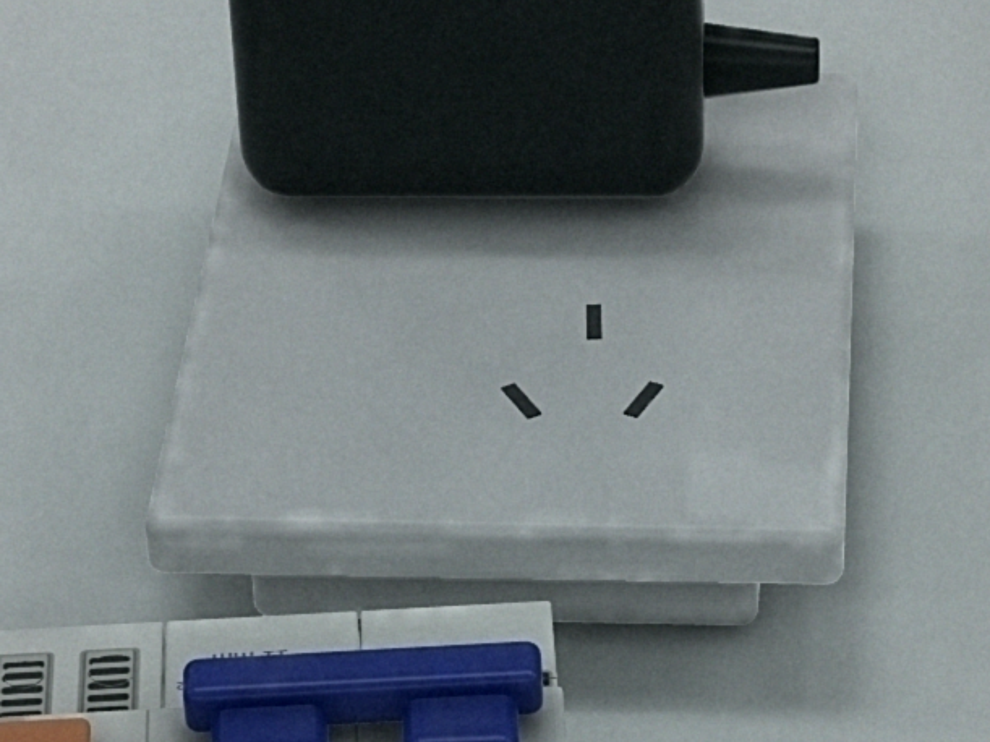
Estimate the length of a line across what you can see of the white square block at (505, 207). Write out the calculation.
Real size ≈ 7.8 cm
Opposite edges: (217, 199), (853, 218)
Size in the image = √((853 - 217)² + (218 - 199)²) = 636 px
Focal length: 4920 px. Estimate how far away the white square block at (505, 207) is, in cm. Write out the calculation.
Depth = focal length × real size / size in the image = 4920 × 7.8 / 636 = 60.3 cm
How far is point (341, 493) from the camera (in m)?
0.554
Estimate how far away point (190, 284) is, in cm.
62.9
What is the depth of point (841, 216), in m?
0.598
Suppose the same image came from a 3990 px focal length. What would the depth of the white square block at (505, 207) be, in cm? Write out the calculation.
Depth = focal length × real size / size in the image = 3990 × 7.8 / 636 = 48.9 cm
